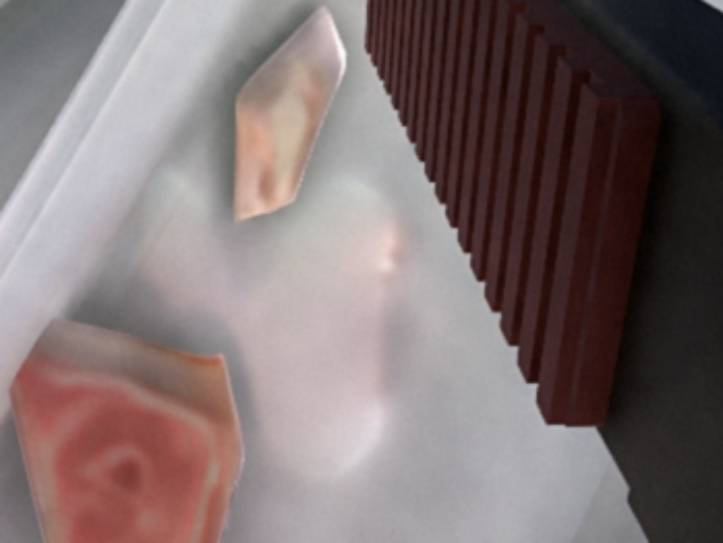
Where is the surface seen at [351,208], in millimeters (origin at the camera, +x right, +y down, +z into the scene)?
(-4, -20, 342)

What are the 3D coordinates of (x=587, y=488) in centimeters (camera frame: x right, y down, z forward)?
(6.8, 6.6, 36.6)

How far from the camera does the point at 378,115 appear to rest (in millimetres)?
344

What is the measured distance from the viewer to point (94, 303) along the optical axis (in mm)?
318

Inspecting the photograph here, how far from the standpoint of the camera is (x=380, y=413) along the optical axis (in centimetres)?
34.6

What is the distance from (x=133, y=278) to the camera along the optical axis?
0.323 meters

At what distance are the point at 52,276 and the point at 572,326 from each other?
21.7cm

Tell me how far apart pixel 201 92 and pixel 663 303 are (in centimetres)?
27.3

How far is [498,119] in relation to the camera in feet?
0.252

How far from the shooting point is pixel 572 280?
0.212 feet

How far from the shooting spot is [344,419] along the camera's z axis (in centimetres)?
34.3

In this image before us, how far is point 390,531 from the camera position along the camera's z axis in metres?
0.348

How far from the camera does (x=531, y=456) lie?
0.361 meters

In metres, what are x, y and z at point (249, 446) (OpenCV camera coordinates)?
(-0.035, 0.053, 0.335)

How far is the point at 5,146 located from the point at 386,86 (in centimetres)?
20.1
